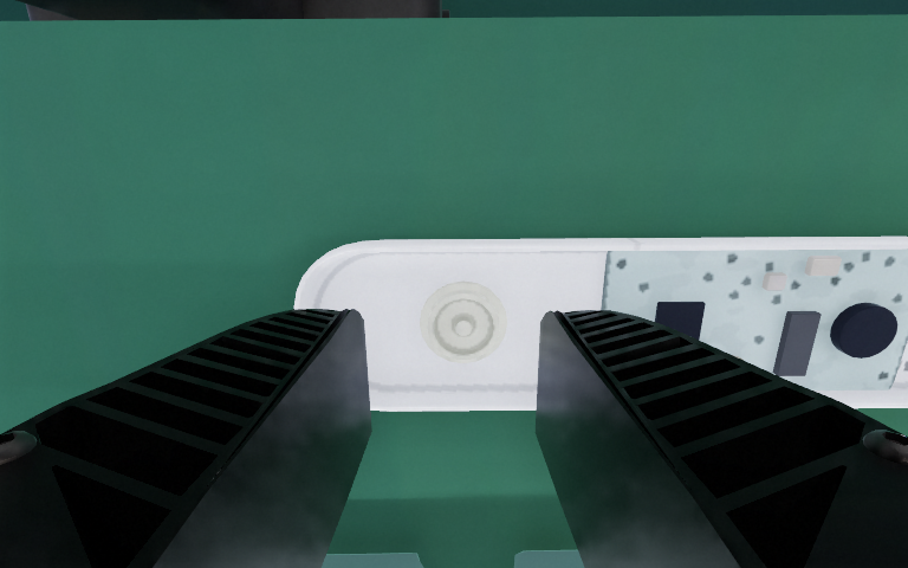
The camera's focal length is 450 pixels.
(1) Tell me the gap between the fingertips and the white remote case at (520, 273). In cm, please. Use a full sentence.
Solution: Right now, the white remote case is 2.5 centimetres from the gripper tips.
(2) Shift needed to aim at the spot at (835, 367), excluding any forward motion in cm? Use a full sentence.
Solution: Aligning the claw with the spot at (835, 367) in the gripper's own frame takes 8.3 centimetres to the right and 0.9 centimetres down.
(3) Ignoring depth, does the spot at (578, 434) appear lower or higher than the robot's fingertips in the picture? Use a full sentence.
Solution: In the picture, the spot at (578, 434) appears lower than the robot's fingertips.
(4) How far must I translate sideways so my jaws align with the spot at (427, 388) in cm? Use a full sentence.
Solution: The left/right gap between the gripper fingers and the spot at (427, 388) measures 0.6 centimetres to the left.
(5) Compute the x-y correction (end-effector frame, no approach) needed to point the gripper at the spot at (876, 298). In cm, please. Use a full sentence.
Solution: The alignment correction needed for the spot at (876, 298) in the end effector's frame is 8.8 centimetres to the right and 0.7 centimetres up.
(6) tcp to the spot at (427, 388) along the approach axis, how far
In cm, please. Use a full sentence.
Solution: The remaining forward travel before the fingers are even with the spot at (427, 388) is 1.5 centimetres.
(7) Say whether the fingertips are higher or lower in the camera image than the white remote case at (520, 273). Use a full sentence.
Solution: In the camera image, the fingertips appear lower than the white remote case at (520, 273).
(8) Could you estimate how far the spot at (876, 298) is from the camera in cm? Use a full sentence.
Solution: The spot at (876, 298) sits 9.4 centimetres from the camera.
